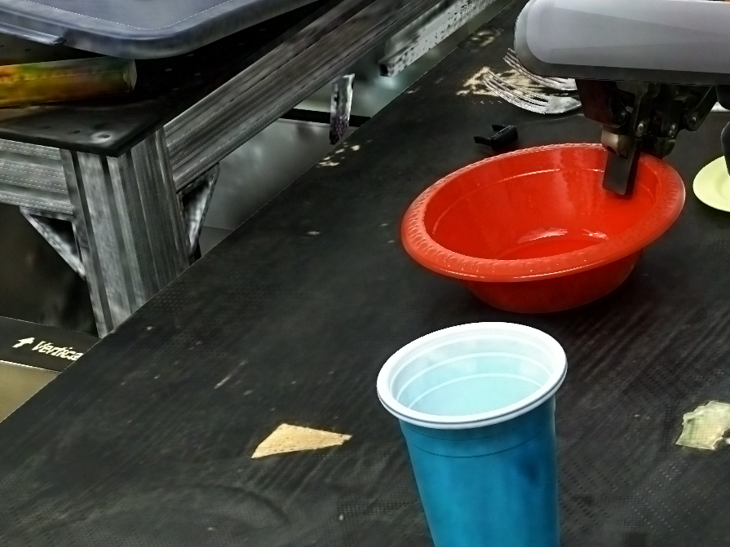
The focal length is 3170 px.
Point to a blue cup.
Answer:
(495, 406)

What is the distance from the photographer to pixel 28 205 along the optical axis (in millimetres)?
2141

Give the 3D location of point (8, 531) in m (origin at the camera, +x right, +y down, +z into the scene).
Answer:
(-0.204, 0.148, 1.811)

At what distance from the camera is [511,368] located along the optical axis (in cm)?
167.6

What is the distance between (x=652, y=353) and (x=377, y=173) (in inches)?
13.50

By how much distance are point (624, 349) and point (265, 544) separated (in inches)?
10.55

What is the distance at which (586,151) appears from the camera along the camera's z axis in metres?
2.01

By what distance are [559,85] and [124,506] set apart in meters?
0.56

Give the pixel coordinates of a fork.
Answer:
[553, 101]

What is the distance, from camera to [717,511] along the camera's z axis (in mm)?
1710

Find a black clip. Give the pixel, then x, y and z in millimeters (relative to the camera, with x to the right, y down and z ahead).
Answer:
(506, 135), at (96, -94, 2153)

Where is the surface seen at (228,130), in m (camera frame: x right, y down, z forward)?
(-0.093, -0.098, 2.164)

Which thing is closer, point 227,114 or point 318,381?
point 318,381

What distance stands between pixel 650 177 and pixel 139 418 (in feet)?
1.15

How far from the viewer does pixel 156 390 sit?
1931mm

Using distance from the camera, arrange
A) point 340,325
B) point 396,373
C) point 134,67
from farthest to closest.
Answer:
point 134,67
point 340,325
point 396,373

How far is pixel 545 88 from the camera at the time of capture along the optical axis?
2233mm

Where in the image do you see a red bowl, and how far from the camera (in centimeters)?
(549, 213), 202.1 centimeters

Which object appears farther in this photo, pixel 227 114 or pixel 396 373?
pixel 227 114

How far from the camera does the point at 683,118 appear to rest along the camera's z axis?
199.7 cm

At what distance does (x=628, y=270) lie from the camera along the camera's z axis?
76.23 inches
